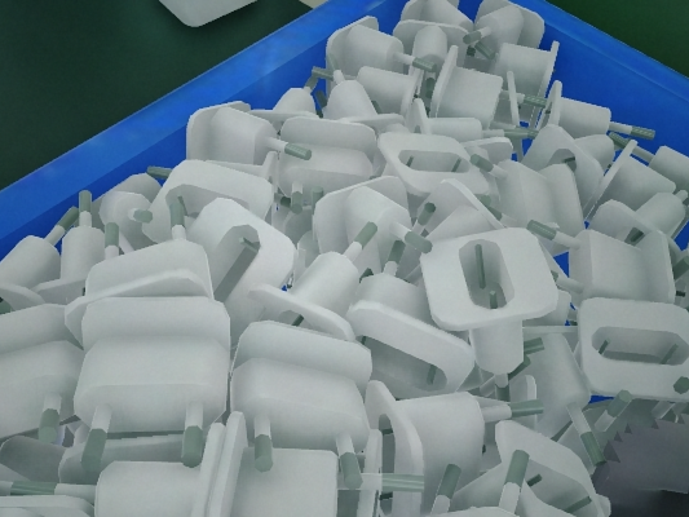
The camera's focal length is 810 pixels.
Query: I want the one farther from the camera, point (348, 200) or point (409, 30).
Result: Point (409, 30).
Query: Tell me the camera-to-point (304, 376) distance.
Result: 19.6 cm.
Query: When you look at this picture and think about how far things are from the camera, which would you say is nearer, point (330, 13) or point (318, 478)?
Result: Point (318, 478).
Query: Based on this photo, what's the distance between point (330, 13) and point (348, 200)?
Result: 12.1 cm.
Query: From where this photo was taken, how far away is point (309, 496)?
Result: 16.3 cm.
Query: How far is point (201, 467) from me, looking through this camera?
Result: 15.7 cm.
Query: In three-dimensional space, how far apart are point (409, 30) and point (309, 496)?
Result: 22.7 cm.
